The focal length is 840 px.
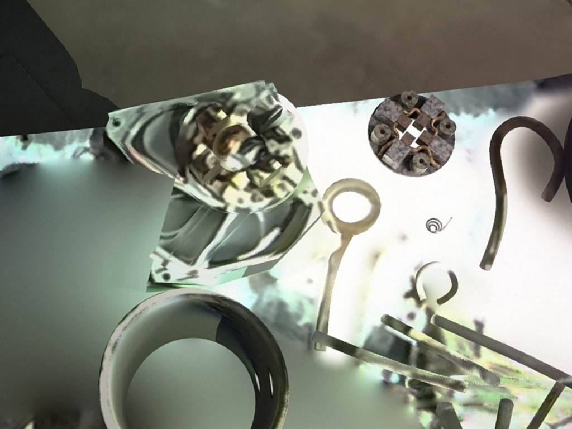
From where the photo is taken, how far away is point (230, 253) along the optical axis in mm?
511

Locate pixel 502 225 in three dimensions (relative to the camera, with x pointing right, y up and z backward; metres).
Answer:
(0.146, -0.007, -0.564)

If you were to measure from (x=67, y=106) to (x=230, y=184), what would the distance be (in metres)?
0.980

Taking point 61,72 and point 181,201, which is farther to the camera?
point 61,72

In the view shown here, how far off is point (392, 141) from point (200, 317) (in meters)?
0.191

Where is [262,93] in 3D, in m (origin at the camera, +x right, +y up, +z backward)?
(-0.015, 0.079, -0.544)

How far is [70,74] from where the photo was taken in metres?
1.442

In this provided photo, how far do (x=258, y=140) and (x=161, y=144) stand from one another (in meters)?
0.062

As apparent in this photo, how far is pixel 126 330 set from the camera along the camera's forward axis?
39.2 cm

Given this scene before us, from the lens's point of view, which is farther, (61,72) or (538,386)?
(61,72)

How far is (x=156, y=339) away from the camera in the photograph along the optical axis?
1.611ft

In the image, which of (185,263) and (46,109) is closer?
(185,263)

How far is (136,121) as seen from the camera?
531 millimetres

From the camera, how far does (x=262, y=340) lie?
1.333 feet

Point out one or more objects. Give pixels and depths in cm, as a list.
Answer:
- ring spanner (369,197): 55.9 cm
- round grey-brown plate (432,144): 56.9 cm
- dark brown hook (500,192): 57.0 cm
- hollow metal tube (114,382): 41.1 cm
- open metal ring (438,265): 55.4 cm
- round metal motor component (270,144): 53.2 cm

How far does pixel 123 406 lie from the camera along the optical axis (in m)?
0.485

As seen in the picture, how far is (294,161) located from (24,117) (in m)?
0.992

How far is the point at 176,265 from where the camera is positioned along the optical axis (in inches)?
19.67
